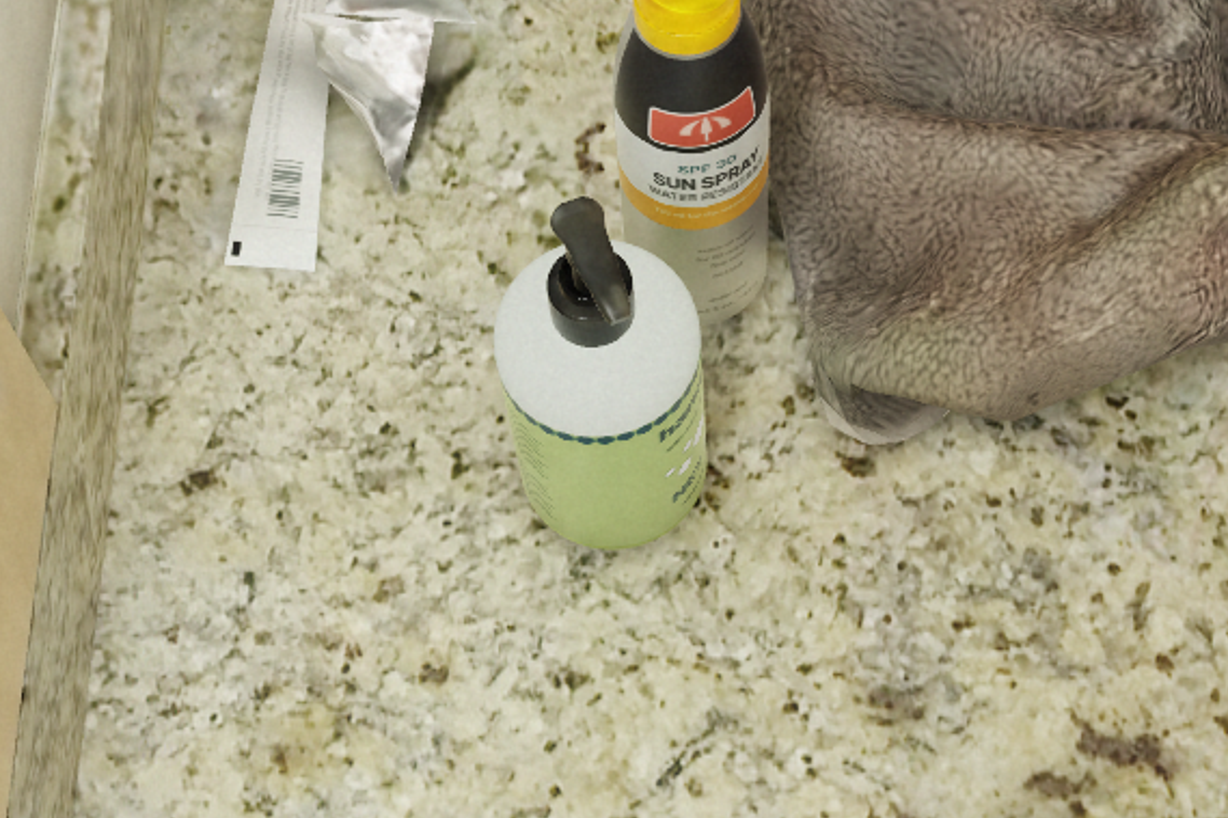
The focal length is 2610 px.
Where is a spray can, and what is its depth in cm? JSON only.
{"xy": [698, 57], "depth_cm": 81.0}
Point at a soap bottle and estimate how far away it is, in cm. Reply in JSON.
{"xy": [575, 406], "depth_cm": 82.2}
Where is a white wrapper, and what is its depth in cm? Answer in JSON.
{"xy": [288, 197], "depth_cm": 99.3}
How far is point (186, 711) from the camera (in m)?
0.918
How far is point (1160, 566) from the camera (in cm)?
90.7
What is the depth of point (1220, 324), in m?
0.887
